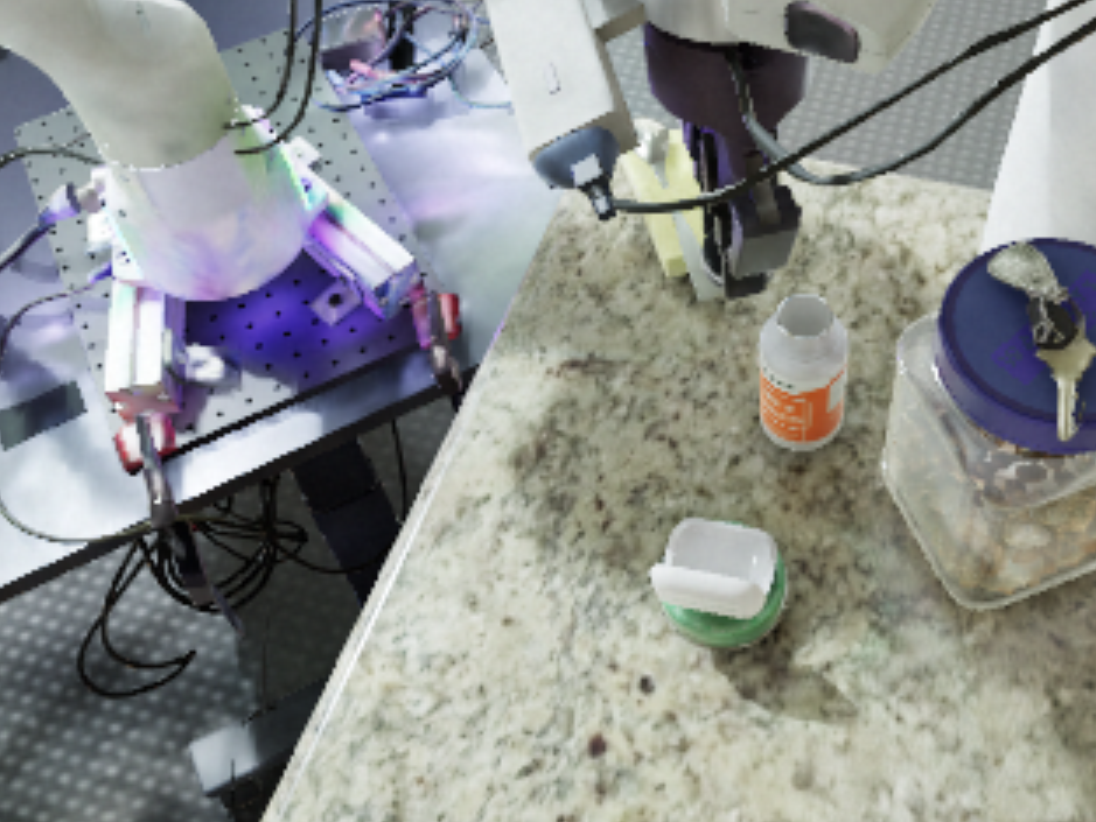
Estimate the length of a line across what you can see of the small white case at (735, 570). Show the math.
Real size ≈ 6.0 cm
Edges: (665, 557), (773, 578)
Apparent size = √((773 − 665)² + (578 − 557)²) = 110 px
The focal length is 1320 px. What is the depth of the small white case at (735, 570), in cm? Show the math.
Depth = focal length × real size / apparent size = 1320 × 6.0 / 110 = 72.0 cm
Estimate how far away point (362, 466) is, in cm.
128.4
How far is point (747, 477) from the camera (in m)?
0.79
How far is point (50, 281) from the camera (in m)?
1.21
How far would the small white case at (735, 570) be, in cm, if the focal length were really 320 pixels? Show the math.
Depth = focal length × real size / apparent size = 320 × 6.0 / 110 = 17.5 cm
